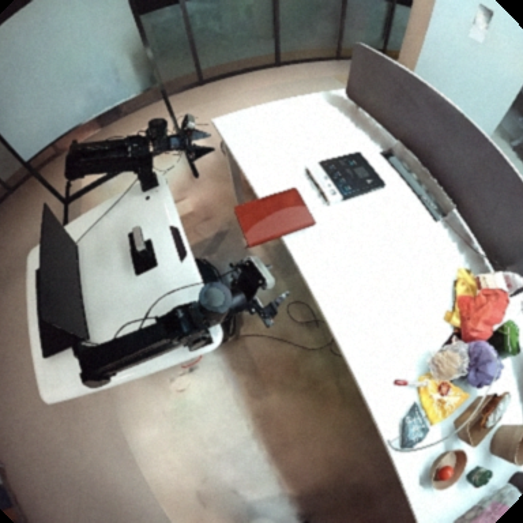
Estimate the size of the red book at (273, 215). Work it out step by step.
Real size ≈ 21.8 cm
Opposite edges: (241, 227), (306, 205)
Apparent size = sqrt((306 - 241)^2 + (227 - 205)^2) = 69 px
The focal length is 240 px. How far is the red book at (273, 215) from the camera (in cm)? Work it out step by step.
Distance from the camera = focal length * real size / apparent size = 240 * 21.8 / 69 = 75.8 cm
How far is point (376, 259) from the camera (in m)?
0.687
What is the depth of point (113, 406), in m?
1.204
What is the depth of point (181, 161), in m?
1.915
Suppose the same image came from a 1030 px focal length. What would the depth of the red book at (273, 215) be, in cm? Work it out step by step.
Distance from the camera = focal length * real size / apparent size = 1030 * 21.8 / 69 = 325.4 cm
